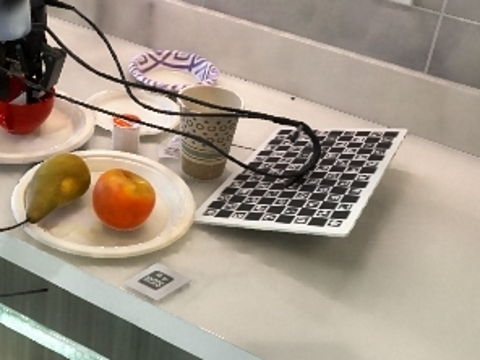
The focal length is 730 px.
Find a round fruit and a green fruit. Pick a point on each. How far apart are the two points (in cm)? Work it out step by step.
Round fruit: pixel (122, 187), depth: about 83.0 cm
Green fruit: pixel (60, 187), depth: about 86.0 cm
Difference in the image plane: about 7.5 cm
Depth difference = 86.0 - 83.0 = 3.0 cm
Distance = sqrt(difference in the image plane^2 + depth difference^2) = sqrt(7.5^2 + 3.0^2) = 8.1 cm
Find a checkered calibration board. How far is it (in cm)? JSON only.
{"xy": [349, 169], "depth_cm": 94.9}
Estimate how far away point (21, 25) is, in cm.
40.3
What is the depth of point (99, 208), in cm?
83.5
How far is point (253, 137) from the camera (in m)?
1.115
